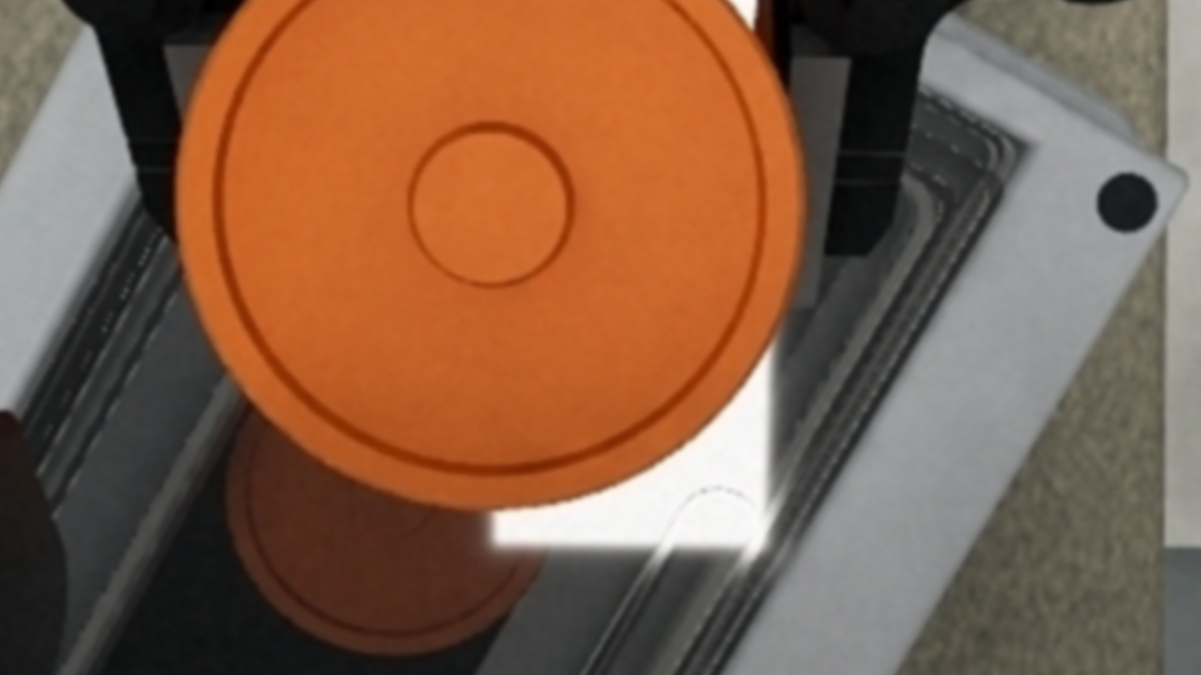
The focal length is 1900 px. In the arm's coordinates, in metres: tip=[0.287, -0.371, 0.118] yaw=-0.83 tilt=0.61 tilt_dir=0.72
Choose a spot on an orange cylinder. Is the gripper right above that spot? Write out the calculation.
Orange cylinder: pixel (466, 162)
Where the gripper would land: (662, 366)
Error right in the picture ≈ -0.015 m
Error up in the picture ≈ 0.016 m
Picture right, in the arm's axes = (cos(yaw), sin(yaw)) = (cos(-0.83), sin(-0.83)) = (0.675, -0.738)
Picture up, in the arm's axes = (-sin(yaw), cos(yaw)) = (0.738, 0.675)
Move = error right · picture right + error up · picture up = -0.015 · (0.675, -0.738) + 0.016 · (0.738, 0.675) = (0.002, 0.022) m
Goal = tip + move = (0.287, -0.371) + (0.002, 0.022) = (0.289, -0.349) m
Length of the move = √(0.002² + 0.022²) = 0.022 m
Lined up (within 0.02 m)? 0.022 ≥ 0.02, so no
